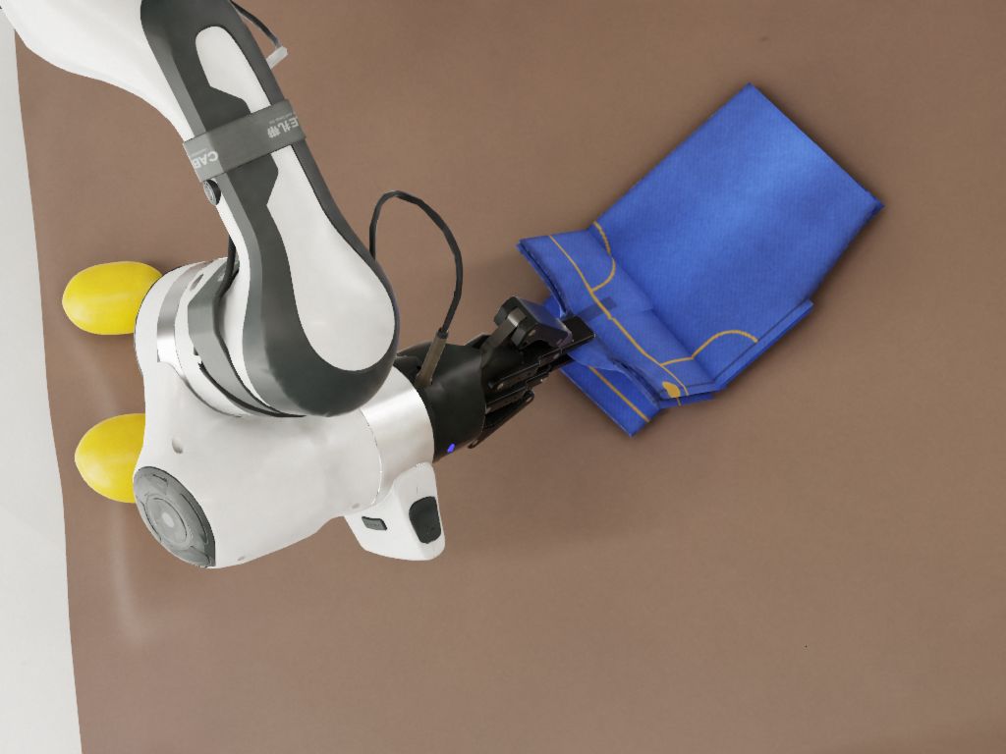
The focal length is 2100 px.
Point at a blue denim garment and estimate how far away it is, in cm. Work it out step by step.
Position in the image: (770, 238)
Edges: (645, 175), (765, 350)
Span in pixels = sqrt((765 - 645)^2 + (350 - 175)^2) = 212 px
Real span: about 16.2 cm
Distance = focal length * real span / span in pixels = 2100 * 16.2 / 212 = 160.5 cm
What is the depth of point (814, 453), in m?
1.470
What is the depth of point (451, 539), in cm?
152.7
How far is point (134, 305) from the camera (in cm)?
159.9
